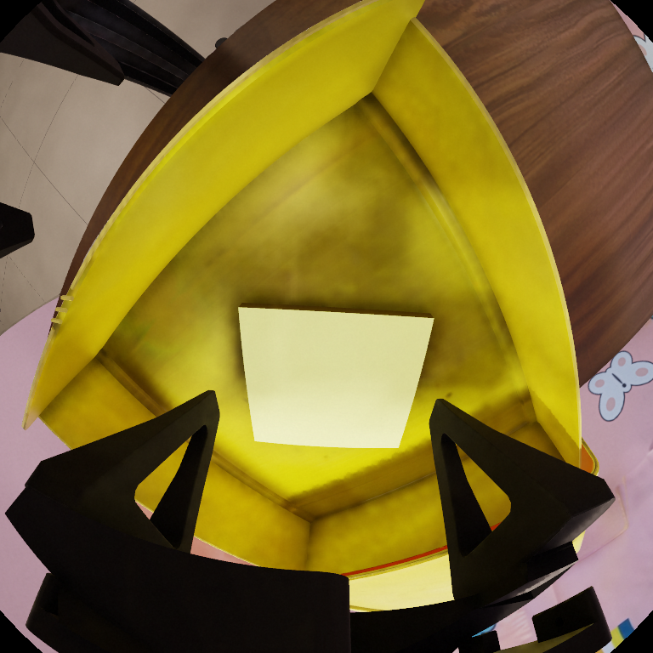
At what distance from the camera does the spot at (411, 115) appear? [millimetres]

roughly 68 mm

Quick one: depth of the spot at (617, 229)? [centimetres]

roughly 22.3 cm

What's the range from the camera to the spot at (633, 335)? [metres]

roughly 0.287 m

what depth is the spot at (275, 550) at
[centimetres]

roughly 15.4 cm

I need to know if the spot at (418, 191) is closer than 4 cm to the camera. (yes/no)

no

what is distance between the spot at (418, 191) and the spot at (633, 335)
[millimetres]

roughly 489 mm

